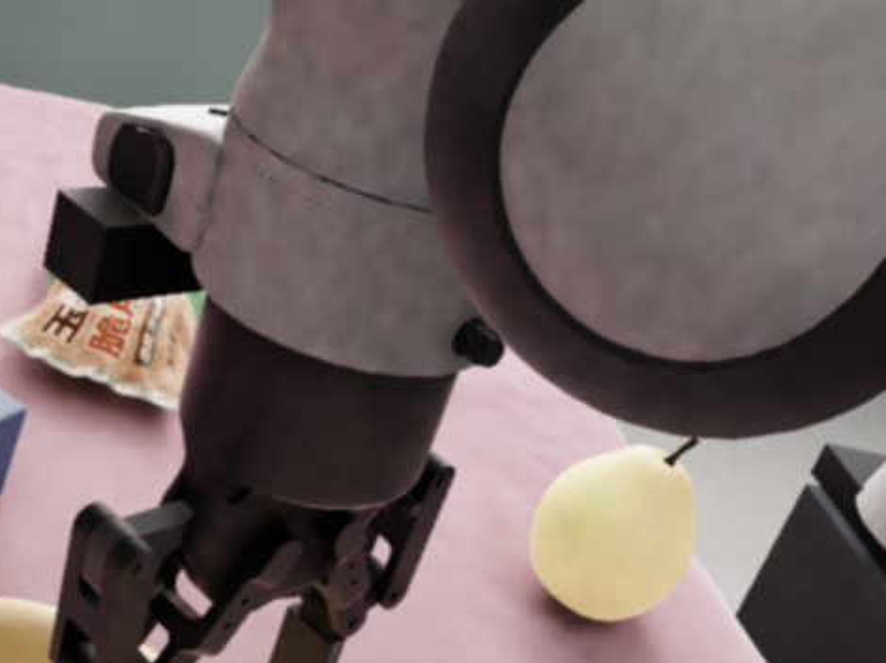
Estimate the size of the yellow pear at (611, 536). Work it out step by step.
Physical size: about 7.5 cm
Opposite edges: (609, 619), (615, 451)
Size in pixels = sqrt((615 - 609)^2 + (619 - 451)^2) = 168 px
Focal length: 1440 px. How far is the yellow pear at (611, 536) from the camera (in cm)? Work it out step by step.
Distance = focal length * physical size / size in pixels = 1440 * 7.5 / 168 = 64.3 cm
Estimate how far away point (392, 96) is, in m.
0.337
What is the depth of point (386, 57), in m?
0.332
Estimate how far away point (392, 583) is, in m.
0.487
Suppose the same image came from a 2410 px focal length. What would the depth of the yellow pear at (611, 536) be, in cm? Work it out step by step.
Distance = focal length * physical size / size in pixels = 2410 * 7.5 / 168 = 107.6 cm
